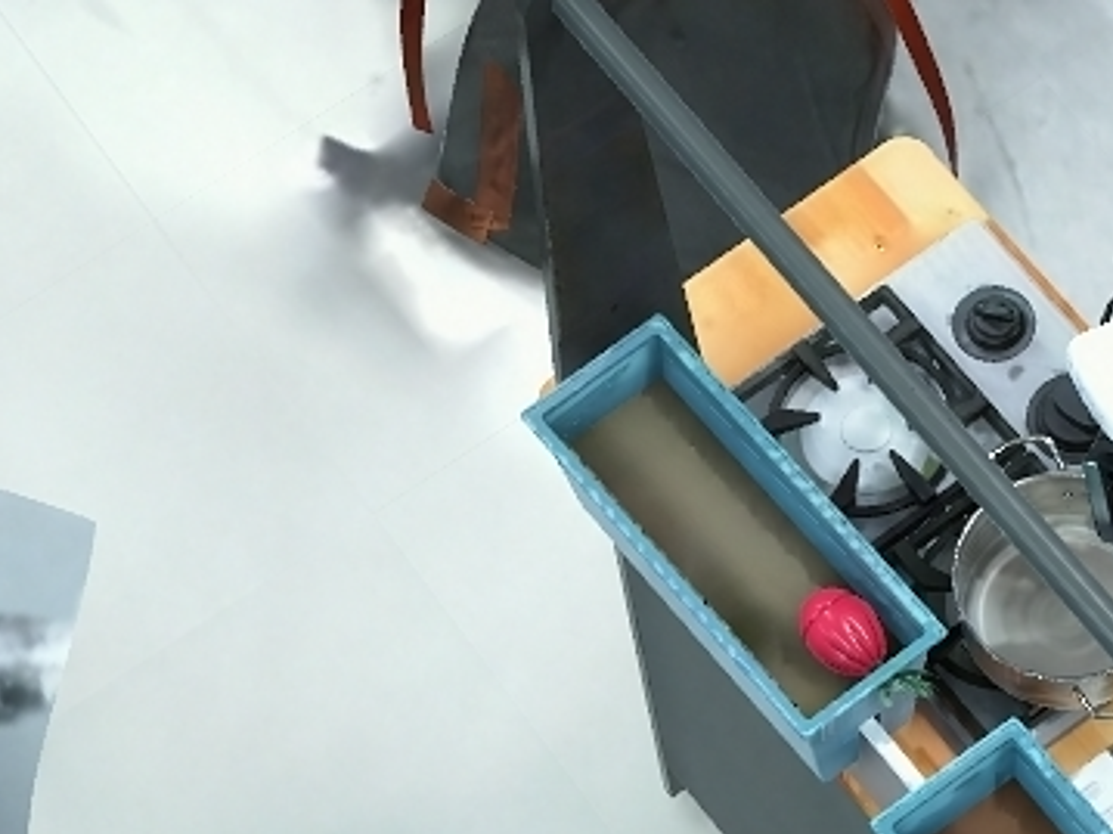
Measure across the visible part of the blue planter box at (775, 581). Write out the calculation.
True size ~ 26.9 cm
Endpoints: (587, 366), (901, 725)
Size in the image = sqrt((901 - 587)**2 + (725 - 366)**2) = 477 px
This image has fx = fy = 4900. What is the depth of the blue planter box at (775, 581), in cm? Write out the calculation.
Distance from the camera = focal length * true size / size in the image = 4900 * 26.9 / 477 = 276.3 cm
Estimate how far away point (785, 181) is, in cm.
350.3
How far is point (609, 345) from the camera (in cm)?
282.1
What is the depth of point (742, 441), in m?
2.76
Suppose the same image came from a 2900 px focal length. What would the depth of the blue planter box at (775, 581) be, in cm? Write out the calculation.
Distance from the camera = focal length * true size / size in the image = 2900 * 26.9 / 477 = 163.5 cm
